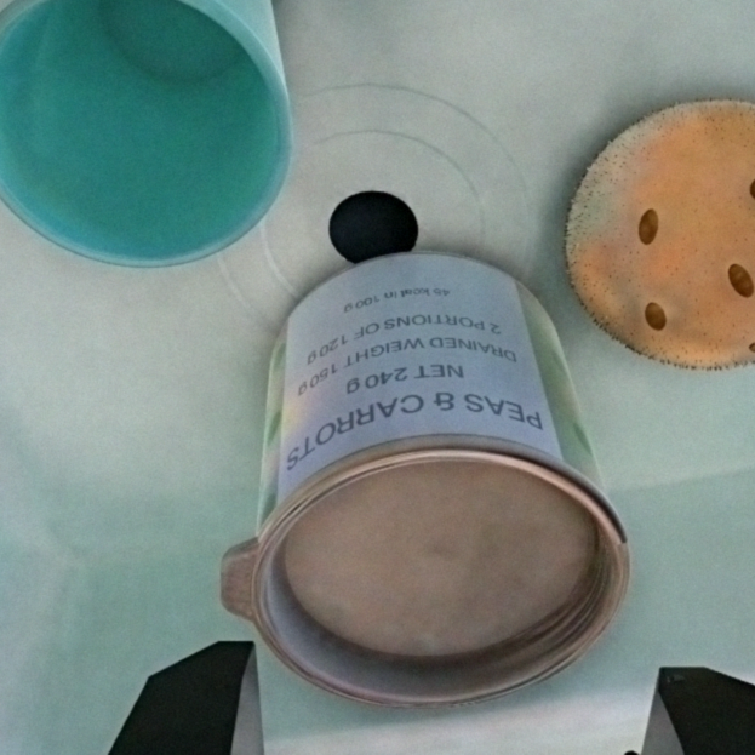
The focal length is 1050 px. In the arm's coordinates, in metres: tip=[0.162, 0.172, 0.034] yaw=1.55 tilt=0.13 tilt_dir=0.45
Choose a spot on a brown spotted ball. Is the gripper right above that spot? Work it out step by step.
Brown spotted ball: at (707, 209)
Spot straight below the gripper: (425, 479)
Offset right in the image ≈ 0.048 m
Offset up in the image ≈ 0.036 m
Image right, in the arm's axes = (cos(yaw), sin(yaw)) = (cos(1.55), sin(1.55)) = (0.021, 1.000)
Image up, in the arm's axes = (-sin(yaw), cos(yaw)) = (-1.000, 0.021)
Move = offset right × image right + offset up × image up = 0.048 × (0.021, 1.000) + 0.036 × (-1.000, 0.021) = (-0.035, 0.049) m
Goal = tip + move = (0.162, 0.172) + (-0.035, 0.049) = (0.127, 0.221) m
Length of the move = √((-0.035)² + 0.049²) = 0.060 m
Lined up (within 0.02 m)? 0.060 ≥ 0.02, so no
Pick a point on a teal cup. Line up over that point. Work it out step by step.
Teal cup: at (147, 113)
Spot straight below the gripper: (425, 479)
Offset right in the image ≈ -0.045 m
Offset up in the image ≈ 0.049 m
Image right, in the arm's axes = (cos(yaw), sin(yaw)) = (cos(1.55), sin(1.55)) = (0.021, 1.000)
Image up, in the arm's axes = (-sin(yaw), cos(yaw)) = (-1.000, 0.021)
Move = offset right × image right + offset up × image up = -0.045 × (0.021, 1.000) + 0.049 × (-1.000, 0.021) = (-0.050, -0.044) m
Goal = tip + move = (0.162, 0.172) + (-0.050, -0.044) = (0.112, 0.128) m
Length of the move = √((-0.050)² + (-0.044)²) = 0.067 m
Already lined up (within 0.02 m)? 0.067 ≥ 0.02, so no
